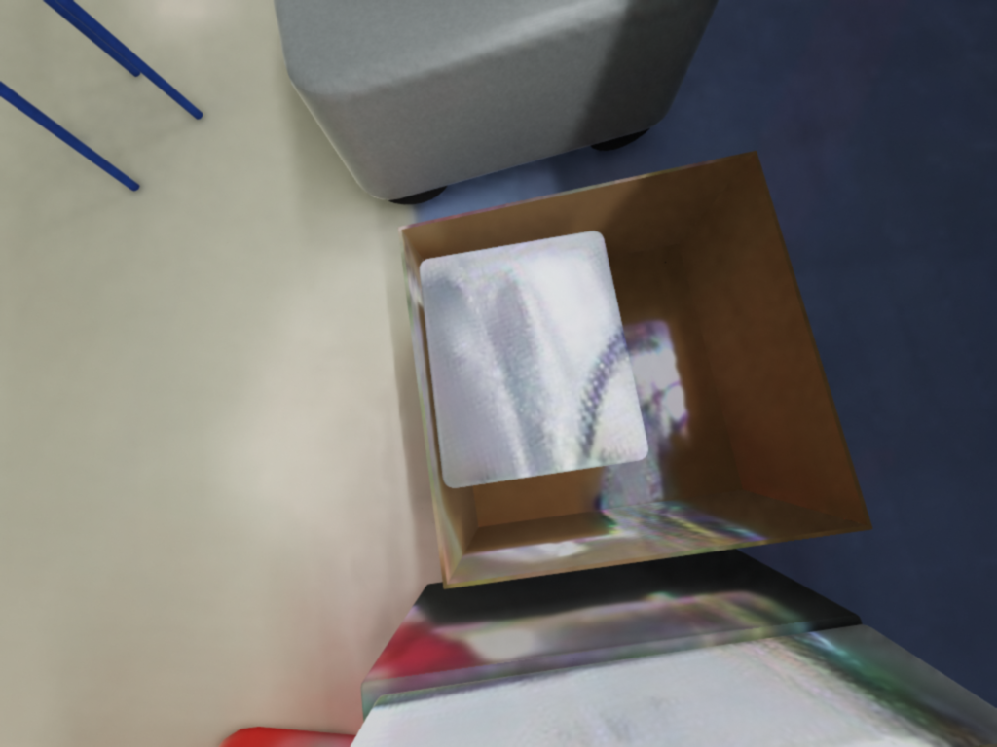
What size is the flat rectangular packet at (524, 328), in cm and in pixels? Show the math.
Physical span ≈ 24.2 cm
Opposite edges: (511, 244), (547, 474)
Span in pixels = √((547 - 511)² + (474 - 244)²) = 233 px
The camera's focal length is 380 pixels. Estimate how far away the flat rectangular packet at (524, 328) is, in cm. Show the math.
Distance from the camera = focal length · physical span / span in pixels = 380 · 24.2 / 233 = 39.5 cm
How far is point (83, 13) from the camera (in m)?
0.55
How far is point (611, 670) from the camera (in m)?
0.31
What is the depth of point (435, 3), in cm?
41.5
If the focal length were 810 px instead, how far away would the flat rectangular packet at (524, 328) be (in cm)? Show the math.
Distance from the camera = focal length · physical span / span in pixels = 810 · 24.2 / 233 = 84.1 cm
